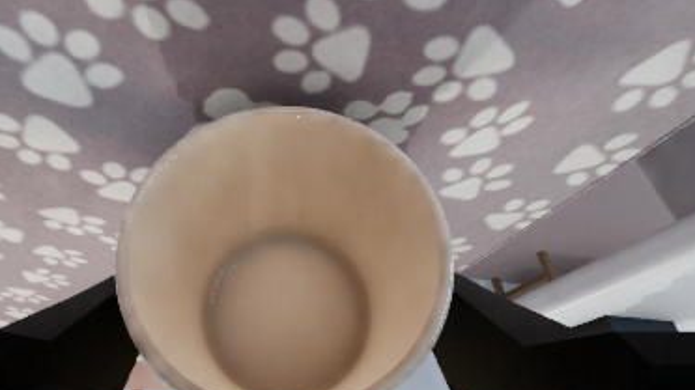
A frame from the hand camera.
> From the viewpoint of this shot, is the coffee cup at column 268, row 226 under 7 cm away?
No.
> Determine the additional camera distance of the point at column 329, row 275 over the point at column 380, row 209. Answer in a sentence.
Along the optical axis, the point at column 329, row 275 is offset behind the point at column 380, row 209 by 3.8 cm.
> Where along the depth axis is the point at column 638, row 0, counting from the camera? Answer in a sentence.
The distance between the lens and the point at column 638, row 0 is 12.3 cm.
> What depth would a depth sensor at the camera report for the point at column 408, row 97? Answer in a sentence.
The point at column 408, row 97 appears at a camera distance of 13.7 cm.
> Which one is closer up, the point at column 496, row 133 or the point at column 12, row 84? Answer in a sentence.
Out of the point at column 496, row 133 and the point at column 12, row 84, closest to the camera is the point at column 12, row 84.
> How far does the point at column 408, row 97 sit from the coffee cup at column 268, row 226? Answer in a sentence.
The real-world distance between the coffee cup at column 268, row 226 and the point at column 408, row 97 is approximately 7.7 cm.
